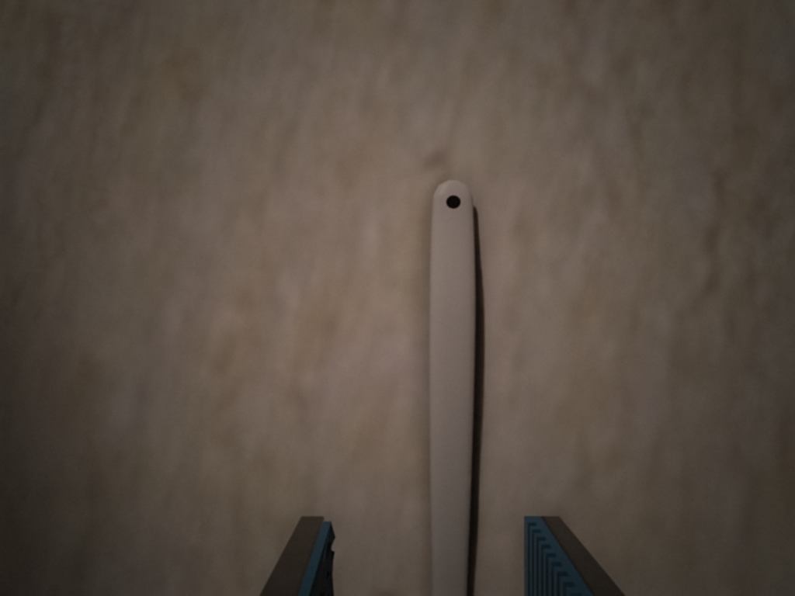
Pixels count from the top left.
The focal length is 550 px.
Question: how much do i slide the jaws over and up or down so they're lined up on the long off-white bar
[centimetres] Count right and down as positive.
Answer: [0.9, -4.0]

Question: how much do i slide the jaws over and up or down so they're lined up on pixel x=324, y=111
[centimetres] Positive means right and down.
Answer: [-3.1, -12.3]

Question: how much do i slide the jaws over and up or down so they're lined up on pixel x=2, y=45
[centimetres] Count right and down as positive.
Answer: [-13.0, -14.4]

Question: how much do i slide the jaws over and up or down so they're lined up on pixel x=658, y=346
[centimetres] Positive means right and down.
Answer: [7.2, -5.1]

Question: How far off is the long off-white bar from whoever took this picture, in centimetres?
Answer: 16.0

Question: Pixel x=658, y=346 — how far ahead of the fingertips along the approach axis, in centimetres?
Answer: 3.2

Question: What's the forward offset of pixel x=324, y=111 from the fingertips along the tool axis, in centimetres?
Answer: 3.3

